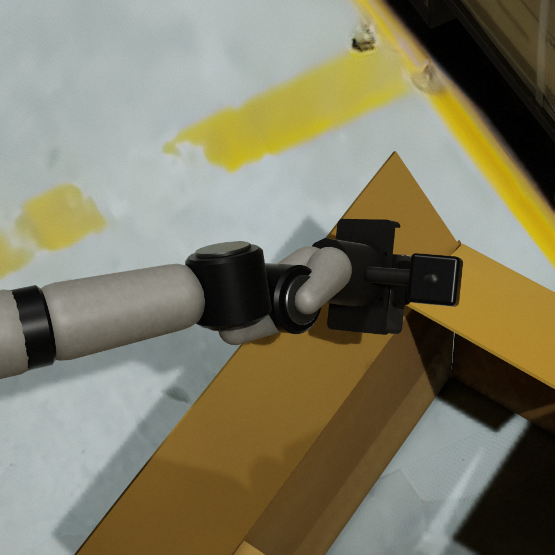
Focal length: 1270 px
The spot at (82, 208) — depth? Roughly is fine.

Maybe 1.8 m.

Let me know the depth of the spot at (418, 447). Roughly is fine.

Approximately 1.6 m.

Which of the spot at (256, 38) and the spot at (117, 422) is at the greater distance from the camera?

The spot at (256, 38) is the farther one.

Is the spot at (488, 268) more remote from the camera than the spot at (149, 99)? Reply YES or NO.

NO

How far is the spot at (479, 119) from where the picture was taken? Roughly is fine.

That's 1.8 m.

